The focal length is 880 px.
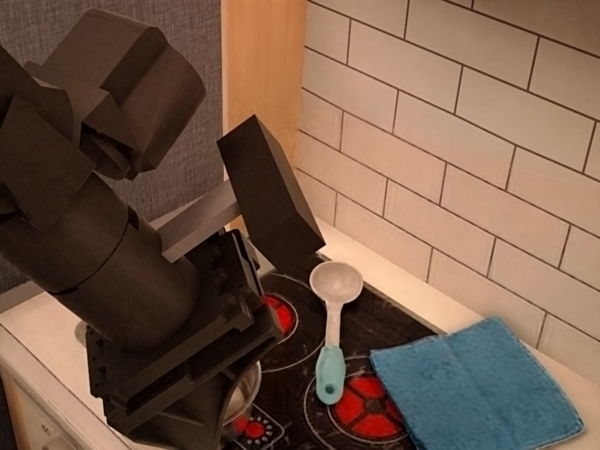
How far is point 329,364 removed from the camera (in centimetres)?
59.0

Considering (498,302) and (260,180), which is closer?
(260,180)

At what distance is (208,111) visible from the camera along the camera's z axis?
814 mm

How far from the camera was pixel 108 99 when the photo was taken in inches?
14.87

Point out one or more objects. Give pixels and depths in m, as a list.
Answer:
- blue cloth [454,383]: 0.583 m

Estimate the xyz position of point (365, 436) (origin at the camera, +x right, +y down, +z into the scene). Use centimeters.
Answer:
(4.1, 13.3, 55.1)

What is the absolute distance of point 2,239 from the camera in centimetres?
37.9

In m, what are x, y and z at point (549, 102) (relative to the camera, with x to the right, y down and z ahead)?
(0.153, -0.075, 0.537)

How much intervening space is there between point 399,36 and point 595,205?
0.17 meters

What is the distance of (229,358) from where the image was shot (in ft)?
1.43

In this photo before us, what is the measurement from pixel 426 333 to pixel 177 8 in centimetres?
33.8

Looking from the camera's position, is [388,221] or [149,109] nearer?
[149,109]

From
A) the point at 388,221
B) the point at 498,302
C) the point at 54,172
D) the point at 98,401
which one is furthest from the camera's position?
the point at 388,221

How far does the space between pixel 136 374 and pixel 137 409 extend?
22mm

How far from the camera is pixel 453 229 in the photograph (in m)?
0.64

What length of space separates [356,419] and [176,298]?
187mm

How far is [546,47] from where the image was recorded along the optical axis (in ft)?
1.72

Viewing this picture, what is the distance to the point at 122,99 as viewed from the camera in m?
0.40
